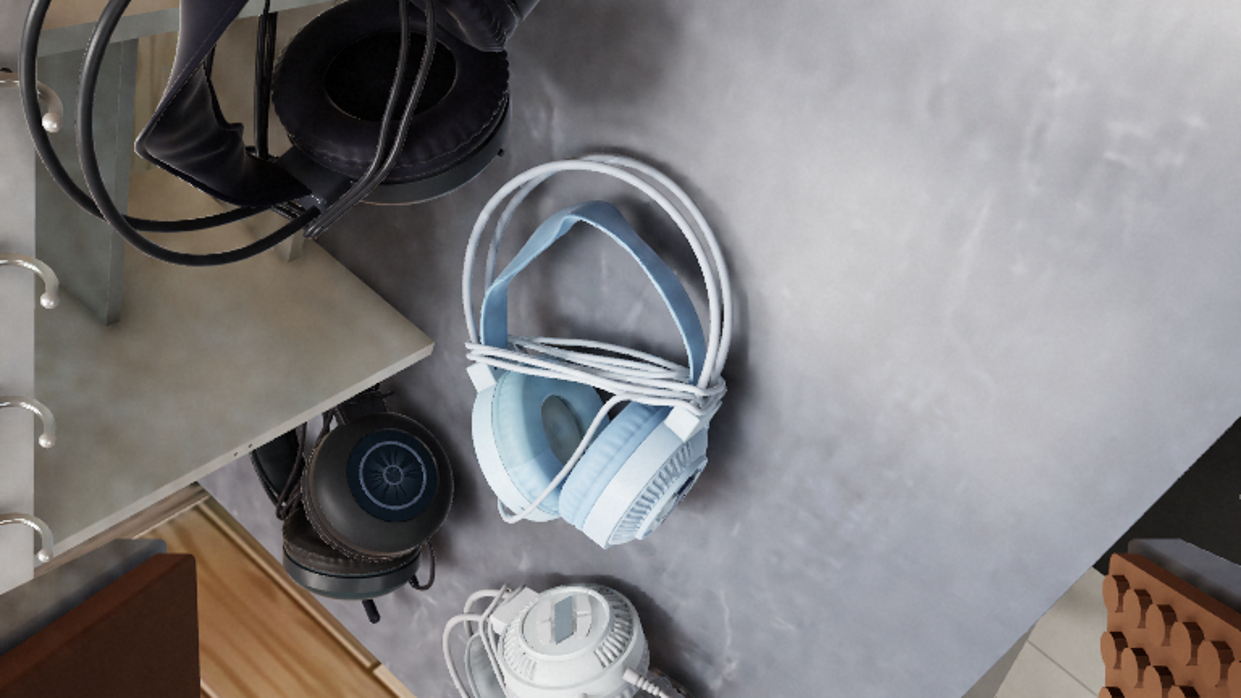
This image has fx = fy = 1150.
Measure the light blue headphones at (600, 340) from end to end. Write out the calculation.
Real span ≈ 22.1 cm
Edges: (589, 153), (612, 544)
Span in the image = √((612 - 589)² + (544 - 153)²) = 392 px
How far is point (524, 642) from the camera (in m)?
0.77
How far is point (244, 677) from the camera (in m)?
1.07
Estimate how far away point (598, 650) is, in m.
0.75
